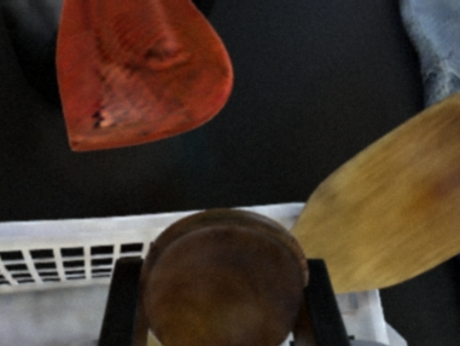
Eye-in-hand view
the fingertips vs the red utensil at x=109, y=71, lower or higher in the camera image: lower
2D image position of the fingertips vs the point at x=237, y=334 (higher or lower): higher
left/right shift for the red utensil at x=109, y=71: 3 cm left
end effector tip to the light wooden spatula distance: 13 cm
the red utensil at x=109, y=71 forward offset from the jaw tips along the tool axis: 5 cm
